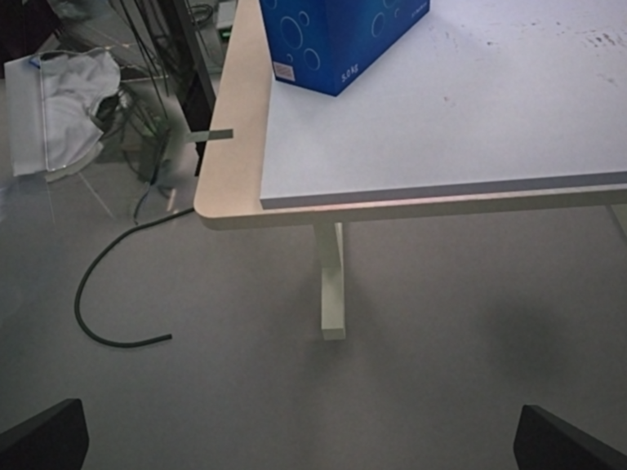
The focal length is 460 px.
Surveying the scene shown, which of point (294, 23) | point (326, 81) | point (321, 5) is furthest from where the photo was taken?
point (326, 81)

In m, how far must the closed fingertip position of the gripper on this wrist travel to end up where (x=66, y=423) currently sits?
0.051

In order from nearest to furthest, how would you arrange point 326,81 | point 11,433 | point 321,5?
point 11,433 → point 321,5 → point 326,81

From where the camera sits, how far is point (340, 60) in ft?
1.859

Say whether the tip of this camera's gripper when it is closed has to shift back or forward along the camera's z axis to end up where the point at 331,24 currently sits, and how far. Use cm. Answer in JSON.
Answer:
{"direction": "forward", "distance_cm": 41.7}

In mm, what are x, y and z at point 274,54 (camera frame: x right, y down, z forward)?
(-51, -237, 599)

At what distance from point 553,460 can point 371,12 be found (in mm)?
581

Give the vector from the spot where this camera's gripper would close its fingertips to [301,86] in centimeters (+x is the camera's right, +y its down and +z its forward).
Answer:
(-1.4, -24.3, 51.0)

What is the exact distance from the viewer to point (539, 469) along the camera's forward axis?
0.317ft

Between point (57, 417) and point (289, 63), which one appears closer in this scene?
point (57, 417)

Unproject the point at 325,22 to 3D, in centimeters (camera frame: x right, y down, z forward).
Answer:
(1.3, -24.0, 51.6)

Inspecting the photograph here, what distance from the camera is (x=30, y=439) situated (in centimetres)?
8.3

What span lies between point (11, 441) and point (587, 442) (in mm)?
103

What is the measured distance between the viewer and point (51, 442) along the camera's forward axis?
0.090 metres

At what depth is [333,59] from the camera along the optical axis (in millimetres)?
554

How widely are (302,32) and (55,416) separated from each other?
0.532 meters

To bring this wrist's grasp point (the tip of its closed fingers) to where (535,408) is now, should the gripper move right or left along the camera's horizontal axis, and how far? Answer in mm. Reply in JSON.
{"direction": "right", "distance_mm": 51}

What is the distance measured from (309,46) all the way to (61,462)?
53.8cm

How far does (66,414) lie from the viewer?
9.6 cm

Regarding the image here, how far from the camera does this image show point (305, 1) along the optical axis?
0.508 meters

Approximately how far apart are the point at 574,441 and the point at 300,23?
0.537 metres

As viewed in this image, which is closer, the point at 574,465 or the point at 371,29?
the point at 574,465

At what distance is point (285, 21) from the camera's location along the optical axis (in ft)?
1.794

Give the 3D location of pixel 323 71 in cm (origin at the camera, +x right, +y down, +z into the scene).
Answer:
(1.3, -20.5, 57.2)

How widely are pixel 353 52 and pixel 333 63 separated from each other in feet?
0.134

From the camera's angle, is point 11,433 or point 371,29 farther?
point 371,29

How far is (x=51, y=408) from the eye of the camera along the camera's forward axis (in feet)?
0.310
